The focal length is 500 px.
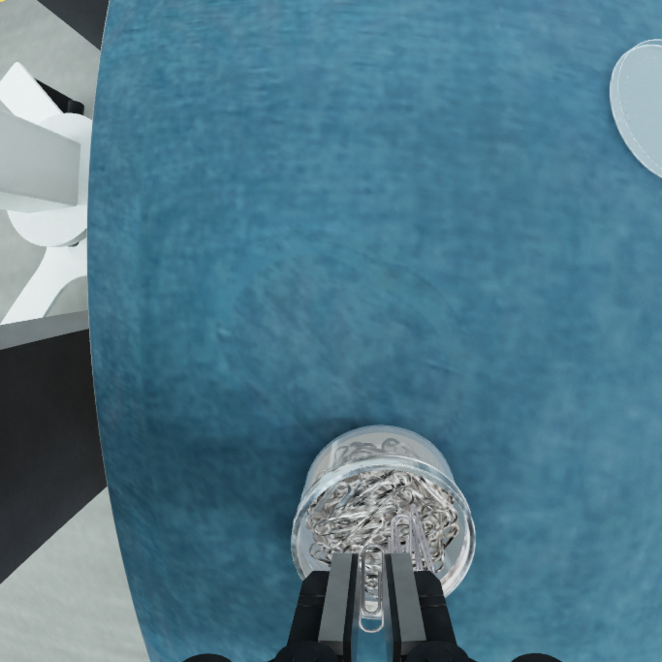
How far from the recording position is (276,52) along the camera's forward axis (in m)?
0.164

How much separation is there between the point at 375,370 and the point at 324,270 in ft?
0.130

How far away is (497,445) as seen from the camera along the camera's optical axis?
175 mm

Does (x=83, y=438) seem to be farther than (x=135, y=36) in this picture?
Yes

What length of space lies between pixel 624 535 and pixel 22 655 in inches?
65.64

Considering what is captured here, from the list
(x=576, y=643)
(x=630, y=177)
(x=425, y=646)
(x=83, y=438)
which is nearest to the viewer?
(x=425, y=646)

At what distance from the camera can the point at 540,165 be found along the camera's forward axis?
0.535 feet

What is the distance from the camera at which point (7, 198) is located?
0.429 metres

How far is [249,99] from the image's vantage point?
0.167 m

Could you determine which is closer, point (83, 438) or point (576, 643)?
point (576, 643)

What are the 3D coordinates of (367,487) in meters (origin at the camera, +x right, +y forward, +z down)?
(0.011, 0.153, 0.050)

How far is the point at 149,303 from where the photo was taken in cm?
17.7

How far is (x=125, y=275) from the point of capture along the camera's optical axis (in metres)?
0.177

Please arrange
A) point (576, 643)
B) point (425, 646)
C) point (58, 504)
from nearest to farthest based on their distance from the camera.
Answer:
point (425, 646) < point (576, 643) < point (58, 504)

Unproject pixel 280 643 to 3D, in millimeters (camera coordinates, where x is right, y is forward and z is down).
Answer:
(-25, 191, 139)

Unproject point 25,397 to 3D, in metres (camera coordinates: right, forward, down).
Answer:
(-0.206, 0.290, 0.041)

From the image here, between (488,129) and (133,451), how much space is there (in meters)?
0.182

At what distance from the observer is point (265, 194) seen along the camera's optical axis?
0.560 ft

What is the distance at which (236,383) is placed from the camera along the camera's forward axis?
17.9cm

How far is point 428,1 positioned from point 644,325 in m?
0.150

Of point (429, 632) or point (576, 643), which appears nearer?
point (429, 632)

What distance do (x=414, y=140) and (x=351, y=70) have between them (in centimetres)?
3.5

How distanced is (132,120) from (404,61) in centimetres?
10.4
